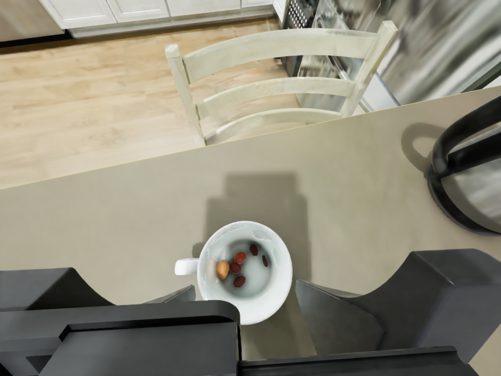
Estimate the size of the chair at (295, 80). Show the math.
Physical size ≈ 43.8 cm
Edge pixels: (180, 96), (376, 70)
Size in the image = √((376 - 180)² + (96 - 70)²) = 198 px
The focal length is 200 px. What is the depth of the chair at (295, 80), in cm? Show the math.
Depth = focal length · physical size / size in the image = 200 · 43.8 / 198 = 44.2 cm
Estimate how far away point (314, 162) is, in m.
0.315
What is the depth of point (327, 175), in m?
0.308
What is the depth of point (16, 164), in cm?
127.2
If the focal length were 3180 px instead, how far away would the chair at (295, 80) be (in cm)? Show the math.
Depth = focal length · physical size / size in the image = 3180 · 43.8 / 198 = 703.5 cm
